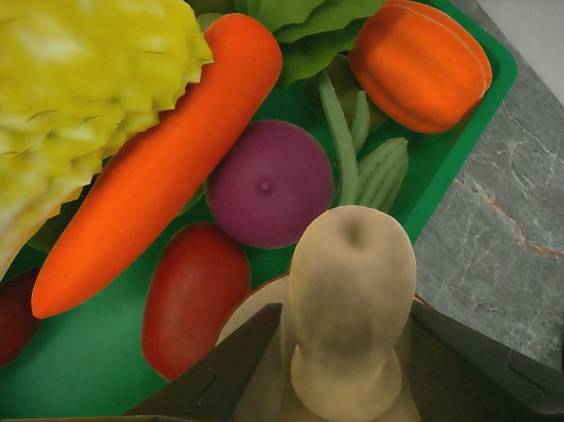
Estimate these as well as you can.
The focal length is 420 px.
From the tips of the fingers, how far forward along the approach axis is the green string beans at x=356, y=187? 4.0 in
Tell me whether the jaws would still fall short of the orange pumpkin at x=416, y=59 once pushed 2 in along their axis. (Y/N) Y
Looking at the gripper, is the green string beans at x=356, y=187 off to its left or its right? Right
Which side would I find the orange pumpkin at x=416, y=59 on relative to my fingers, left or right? Right
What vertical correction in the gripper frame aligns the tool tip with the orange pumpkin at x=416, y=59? Up: 2.9 in
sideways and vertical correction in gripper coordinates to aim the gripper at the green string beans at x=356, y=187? Right: 0.7 in; up: 0.6 in
